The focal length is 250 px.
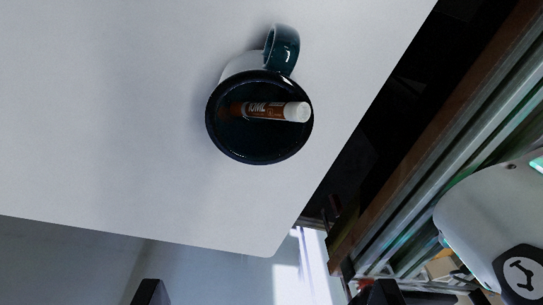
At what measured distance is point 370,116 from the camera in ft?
1.712

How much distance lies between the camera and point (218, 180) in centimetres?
40.1

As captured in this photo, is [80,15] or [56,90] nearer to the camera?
[80,15]

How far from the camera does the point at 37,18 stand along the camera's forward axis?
0.847 ft

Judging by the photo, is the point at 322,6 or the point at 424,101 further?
the point at 424,101

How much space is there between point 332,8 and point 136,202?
409 mm

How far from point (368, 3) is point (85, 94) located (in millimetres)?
345

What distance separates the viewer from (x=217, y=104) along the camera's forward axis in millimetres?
225

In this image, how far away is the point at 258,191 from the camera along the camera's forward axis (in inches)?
16.53

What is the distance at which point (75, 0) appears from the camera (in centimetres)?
25.0

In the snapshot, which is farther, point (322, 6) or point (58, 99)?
point (58, 99)

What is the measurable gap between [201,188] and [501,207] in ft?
1.278

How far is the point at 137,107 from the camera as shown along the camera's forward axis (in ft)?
1.053

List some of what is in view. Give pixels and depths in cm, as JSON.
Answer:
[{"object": "marker", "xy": [303, 111], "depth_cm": 22.8}]

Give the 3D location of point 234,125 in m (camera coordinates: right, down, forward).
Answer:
(-0.044, -0.032, 0.293)

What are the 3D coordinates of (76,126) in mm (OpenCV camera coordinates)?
(-260, -35, 332)

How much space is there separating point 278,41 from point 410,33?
175 millimetres

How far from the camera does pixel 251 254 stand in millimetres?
527
